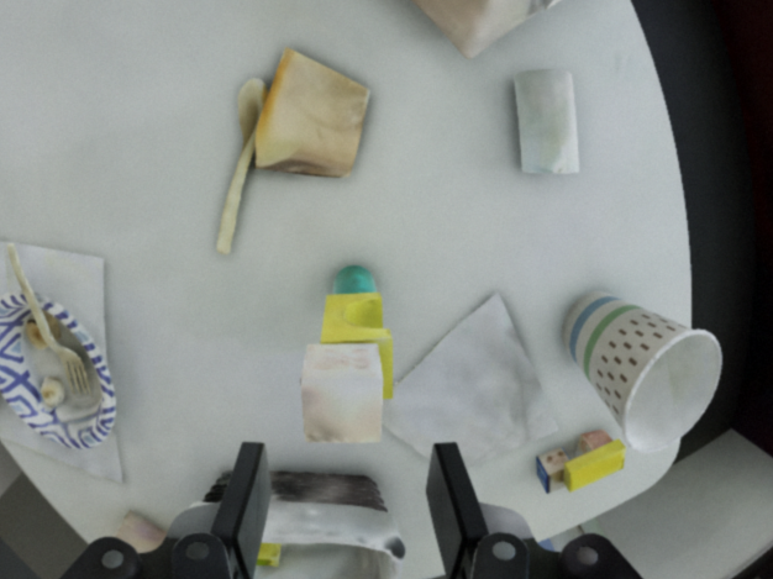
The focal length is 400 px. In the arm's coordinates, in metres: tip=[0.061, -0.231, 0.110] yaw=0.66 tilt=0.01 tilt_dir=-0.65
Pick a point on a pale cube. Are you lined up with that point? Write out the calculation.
Pale cube: pixel (346, 400)
Where the gripper would land: (349, 416)
Gap right in the picture ≈ -0.001 m
Gap up in the picture ≈ 0.007 m
Picture right, in the arm's axes = (cos(yaw), sin(yaw)) = (cos(0.66), sin(0.66)) = (0.790, 0.613)
Picture up, in the arm's axes = (-sin(yaw), cos(yaw)) = (-0.613, 0.790)
Move = gap right · picture right + gap up · picture up = -0.001 · (0.790, 0.613) + 0.007 · (-0.613, 0.790) = (-0.005, 0.005) m
New position = tip + move = (0.061, -0.231) + (-0.005, 0.005) = (0.056, -0.226) m
Length of the move = √((-0.005)² + 0.005²) = 0.007 m
Lined up (within 0.02 m)? 0.007 < 0.02, so yes
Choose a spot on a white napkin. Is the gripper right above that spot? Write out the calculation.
White napkin: pixel (443, 404)
Where the gripper would land: (349, 416)
Gap right in the picture ≈ 0.078 m
Gap up in the picture ≈ -0.096 m, after correcting for the viewing angle (in raw pixels, the point is above the landing spot)
Picture right, in the arm's axes = (cos(yaw), sin(yaw)) = (cos(0.66), sin(0.66)) = (0.790, 0.613)
Picture up, in the arm's axes = (-sin(yaw), cos(yaw)) = (-0.613, 0.790)
Move = gap right · picture right + gap up · picture up = 0.078 · (0.790, 0.613) + (-0.096) · (-0.613, 0.790) = (0.120, -0.028) m
New position = tip + move = (0.061, -0.231) + (0.120, -0.028) = (0.181, -0.259) m
Length of the move = √(0.120² + (-0.028)²) = 0.123 m
Lined up (within 0.02 m)? 0.123 ≥ 0.02, so no
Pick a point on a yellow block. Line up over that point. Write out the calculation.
Yellow block: pixel (361, 312)
Where the gripper would land: (349, 416)
Gap right in the picture ≈ 0.007 m
Gap up in the picture ≈ 0.011 m
Picture right, in the arm's axes = (cos(yaw), sin(yaw)) = (cos(0.66), sin(0.66)) = (0.790, 0.613)
Picture up, in the arm's axes = (-sin(yaw), cos(yaw)) = (-0.613, 0.790)
Move = gap right · picture right + gap up · picture up = 0.007 · (0.790, 0.613) + 0.011 · (-0.613, 0.790) = (-0.001, 0.013) m
New position = tip + move = (0.061, -0.231) + (-0.001, 0.013) = (0.060, -0.218) m
Length of the move = √((-0.001)² + 0.013²) = 0.013 m
Already lined up (within 0.02 m)? 0.013 < 0.02, so yes
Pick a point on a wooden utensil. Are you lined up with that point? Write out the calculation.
Wooden utensil: pixel (254, 89)
Where the gripper would land: (349, 416)
Gap right in the picture ≈ -0.059 m
Gap up in the picture ≈ 0.138 m
Picture right, in the arm's axes = (cos(yaw), sin(yaw)) = (cos(0.66), sin(0.66)) = (0.790, 0.613)
Picture up, in the arm's axes = (-sin(yaw), cos(yaw)) = (-0.613, 0.790)
Move = gap right · picture right + gap up · picture up = -0.059 · (0.790, 0.613) + 0.138 · (-0.613, 0.790) = (-0.131, 0.073) m
New position = tip + move = (0.061, -0.231) + (-0.131, 0.073) = (-0.070, -0.158) m
Length of the move = √((-0.131)² + 0.073²) = 0.150 m
Lined up (within 0.02 m)? 0.150 ≥ 0.02, so no
